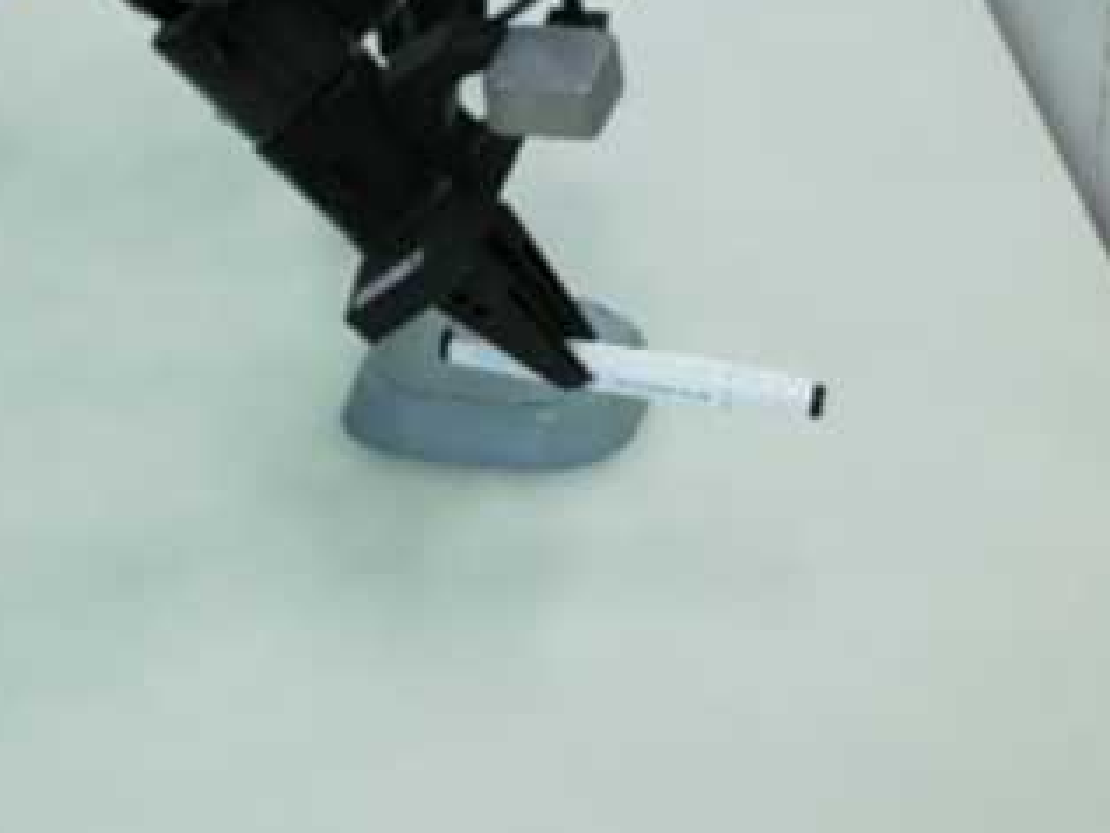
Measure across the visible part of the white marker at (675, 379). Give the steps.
True size ≈ 5.5 cm
Endpoints: (584, 365), (727, 387)
Size in pixels = √((727 − 584)² + (387 − 365)²) = 145 px
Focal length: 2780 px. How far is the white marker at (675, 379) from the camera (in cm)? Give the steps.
Depth = focal length × true size ÷ size in pixels = 2780 × 5.5 ÷ 145 = 105.4 cm
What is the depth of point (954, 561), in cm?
109.2
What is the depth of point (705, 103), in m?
1.495
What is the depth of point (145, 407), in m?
1.248
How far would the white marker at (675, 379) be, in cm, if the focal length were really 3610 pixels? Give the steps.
Depth = focal length × true size ÷ size in pixels = 3610 × 5.5 ÷ 145 = 136.9 cm
